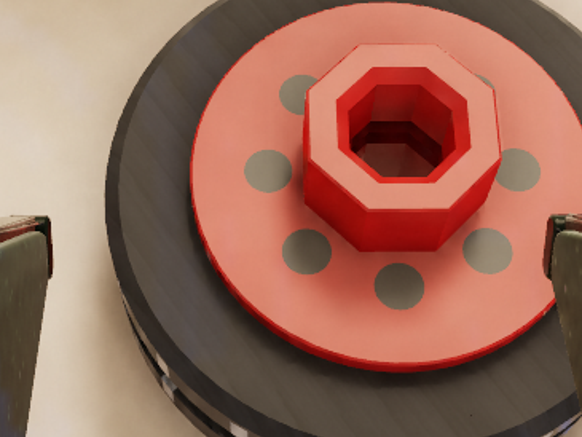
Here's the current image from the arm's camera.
Q: I need to know which of pixel <188, 345> and pixel <78, 98> is farther from the camera.
A: pixel <78, 98>
Q: need distance pixel <297, 313> to the red hub seen at <423, 184>
(in centimeters) No need to be exact. Number only.
A: 2
Q: From the camera, how far is the red hub seen at <423, 184> (centimeters)? No need to be exact. Number only.
A: 14
